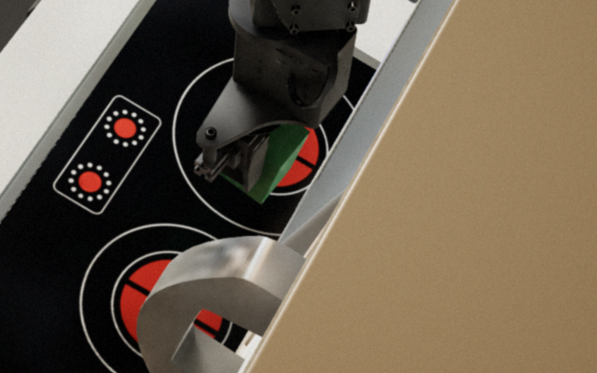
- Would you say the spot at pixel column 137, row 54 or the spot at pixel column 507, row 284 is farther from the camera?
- The spot at pixel column 137, row 54 is the more distant one.
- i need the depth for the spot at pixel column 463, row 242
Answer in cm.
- 32.6 centimetres or so.
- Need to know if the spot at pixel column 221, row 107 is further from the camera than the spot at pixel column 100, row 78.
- No.
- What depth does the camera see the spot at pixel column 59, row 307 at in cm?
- 71.7 centimetres, roughly.
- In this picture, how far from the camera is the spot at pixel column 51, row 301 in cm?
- 71.7 centimetres from the camera.
